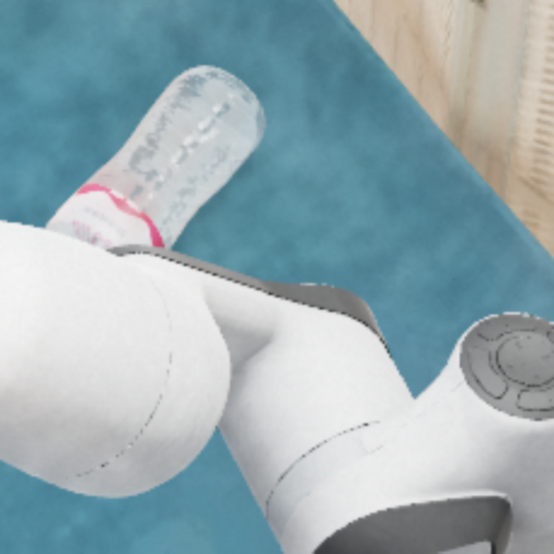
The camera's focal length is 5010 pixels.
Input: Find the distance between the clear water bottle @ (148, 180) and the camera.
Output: 3.04m
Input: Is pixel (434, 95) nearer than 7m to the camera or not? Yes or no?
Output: yes
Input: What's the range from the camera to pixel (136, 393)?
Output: 2.31m
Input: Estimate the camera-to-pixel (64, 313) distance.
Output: 2.27m
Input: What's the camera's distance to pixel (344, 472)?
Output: 2.52m
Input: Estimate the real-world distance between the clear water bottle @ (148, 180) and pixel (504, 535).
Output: 0.56m
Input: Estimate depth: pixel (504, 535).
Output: 2.54m
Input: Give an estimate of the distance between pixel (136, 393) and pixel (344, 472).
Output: 0.24m
